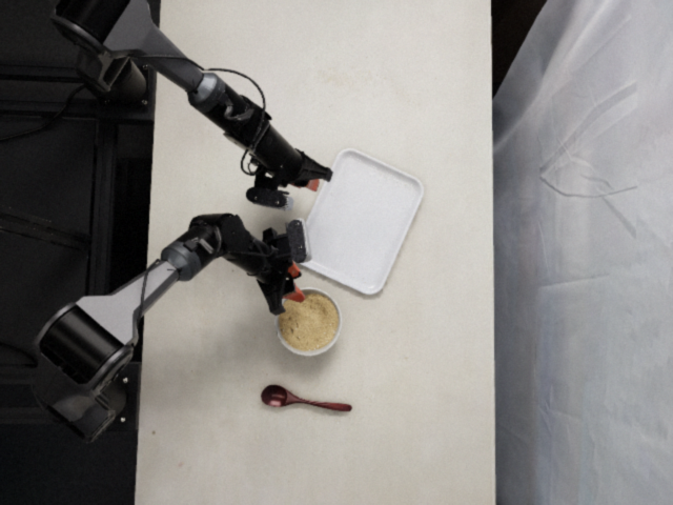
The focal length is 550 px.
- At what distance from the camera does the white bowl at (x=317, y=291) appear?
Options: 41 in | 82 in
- 41 in
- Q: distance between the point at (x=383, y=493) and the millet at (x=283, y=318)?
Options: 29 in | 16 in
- 16 in
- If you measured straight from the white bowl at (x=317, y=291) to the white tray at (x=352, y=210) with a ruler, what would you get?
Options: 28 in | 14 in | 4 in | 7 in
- 7 in
